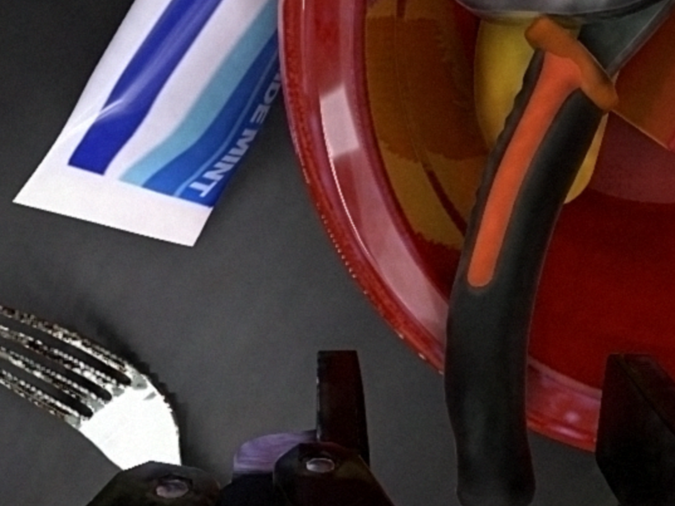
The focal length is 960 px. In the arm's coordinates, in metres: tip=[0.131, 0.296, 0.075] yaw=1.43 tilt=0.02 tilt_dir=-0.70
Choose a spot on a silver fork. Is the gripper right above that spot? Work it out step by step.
Silver fork: pixel (136, 417)
Where the gripper would land: (464, 364)
Offset right in the picture ≈ -0.074 m
Offset up in the picture ≈ -0.043 m
Picture right, in the arm's axes = (cos(yaw), sin(yaw)) = (cos(1.43), sin(1.43)) = (0.140, 0.990)
Picture up, in the arm's axes = (-sin(yaw), cos(yaw)) = (-0.990, 0.140)
Move = offset right × picture right + offset up × picture up = -0.074 × (0.140, 0.990) + (-0.043) × (-0.990, 0.140) = (0.032, -0.079) m
Goal = tip + move = (0.131, 0.296) + (0.032, -0.079) = (0.163, 0.217) m
Length of the move = √(0.032² + (-0.079)²) = 0.085 m
Lined up (within 0.02 m)? 0.085 ≥ 0.02, so no
